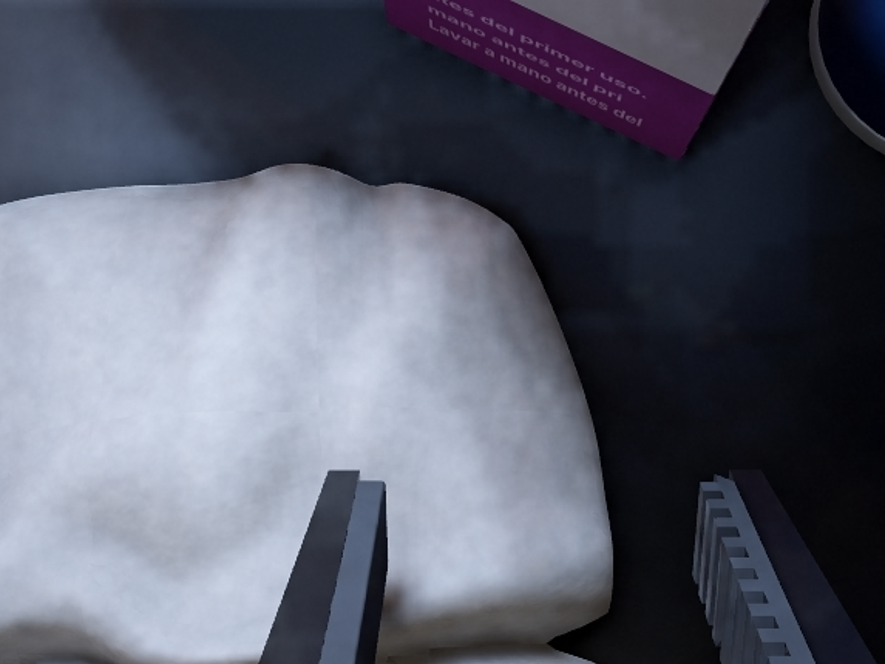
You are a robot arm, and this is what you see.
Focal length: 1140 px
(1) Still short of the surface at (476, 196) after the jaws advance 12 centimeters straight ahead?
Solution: no
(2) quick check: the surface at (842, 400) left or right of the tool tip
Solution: right
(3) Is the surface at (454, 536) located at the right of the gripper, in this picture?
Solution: no
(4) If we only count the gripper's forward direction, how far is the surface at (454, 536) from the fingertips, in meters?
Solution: approx. 0.013 meters
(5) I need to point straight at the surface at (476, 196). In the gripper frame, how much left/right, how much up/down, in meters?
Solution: left 0.008 meters, up 0.024 meters
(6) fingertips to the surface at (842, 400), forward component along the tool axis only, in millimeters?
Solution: approx. 40 millimeters
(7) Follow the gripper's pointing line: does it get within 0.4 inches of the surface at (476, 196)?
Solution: no
